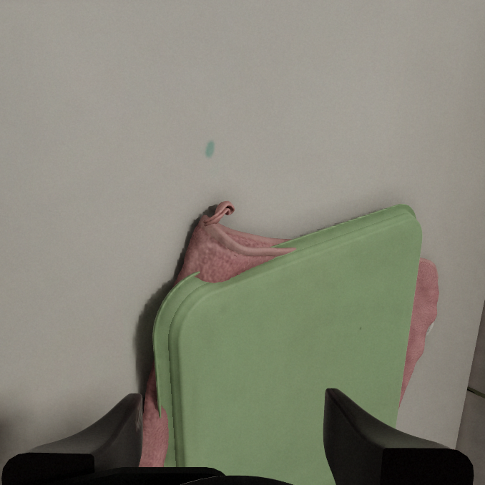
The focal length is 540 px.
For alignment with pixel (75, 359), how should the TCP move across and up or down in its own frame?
The alignment correction needed for pixel (75, 359) in the gripper's frame is 8.4 centimeters left and 1.1 centimeters down.
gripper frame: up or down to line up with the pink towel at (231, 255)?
In the gripper's frame, the vertical direction toward the pink towel at (231, 255) is up.
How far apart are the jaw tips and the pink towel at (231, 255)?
Something like 11.7 centimeters.
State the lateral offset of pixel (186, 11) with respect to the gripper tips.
Should be 2.3 centimeters left.
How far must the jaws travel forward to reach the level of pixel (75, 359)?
Something like 8.2 centimeters.
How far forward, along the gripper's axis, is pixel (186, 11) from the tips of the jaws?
About 10.7 centimeters along the axis.
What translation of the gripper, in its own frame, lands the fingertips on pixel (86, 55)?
You'd move 6.6 centimeters left, 14.0 centimeters up and 7.4 centimeters forward.
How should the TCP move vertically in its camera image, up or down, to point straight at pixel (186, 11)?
Up, in the image.
